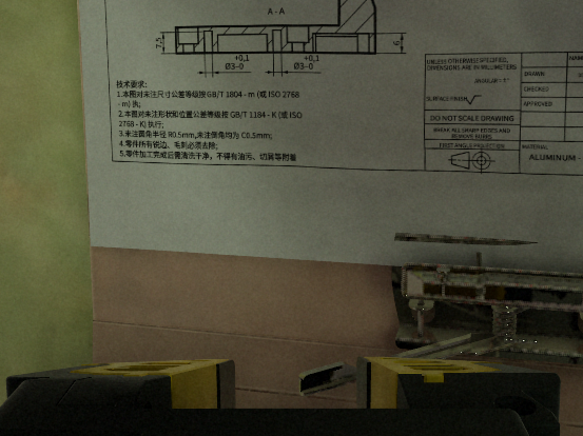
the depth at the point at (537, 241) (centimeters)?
20
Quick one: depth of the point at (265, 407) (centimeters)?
24
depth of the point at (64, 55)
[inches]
9
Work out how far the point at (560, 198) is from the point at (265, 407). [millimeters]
115
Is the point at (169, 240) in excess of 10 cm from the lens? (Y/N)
Y
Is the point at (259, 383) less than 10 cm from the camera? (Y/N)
N
